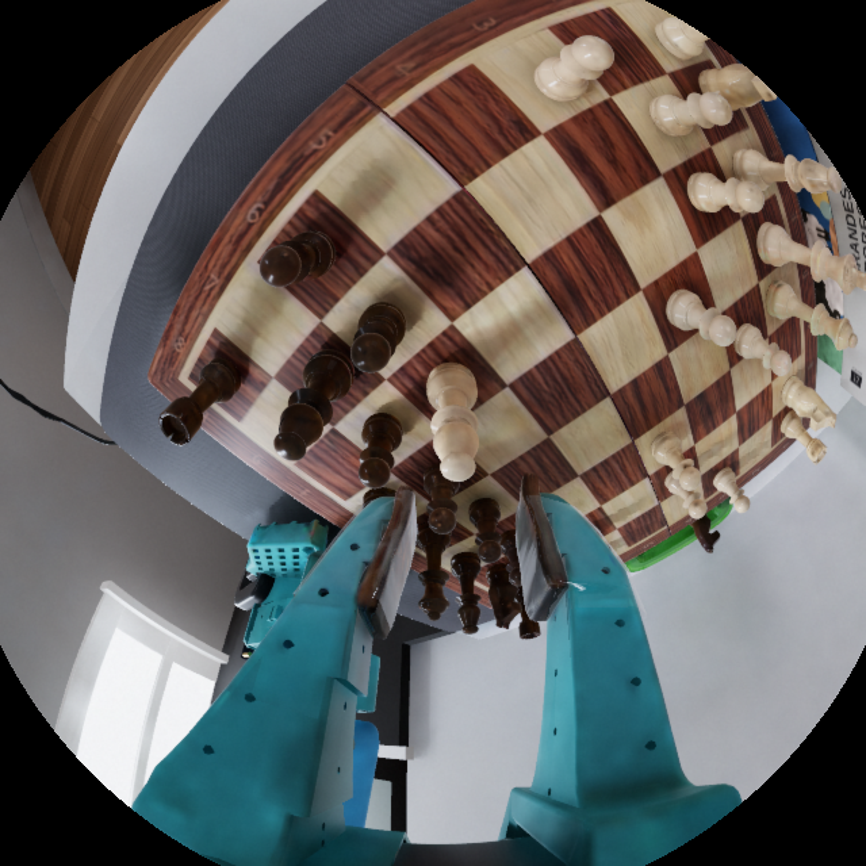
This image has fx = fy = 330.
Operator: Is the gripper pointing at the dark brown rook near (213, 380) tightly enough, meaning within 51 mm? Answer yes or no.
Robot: No
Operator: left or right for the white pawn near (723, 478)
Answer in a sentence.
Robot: The white pawn near (723, 478) is positioned to the gripper's right.
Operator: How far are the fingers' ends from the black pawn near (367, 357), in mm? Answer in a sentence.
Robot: Measured at the fingertips, my distance to the black pawn near (367, 357) is 42 mm.
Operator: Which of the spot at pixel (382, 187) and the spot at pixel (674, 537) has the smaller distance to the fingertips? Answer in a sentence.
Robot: The jaws are nearer to one of the spot at pixel (382, 187) and the spot at pixel (674, 537), namely the spot at pixel (382, 187).
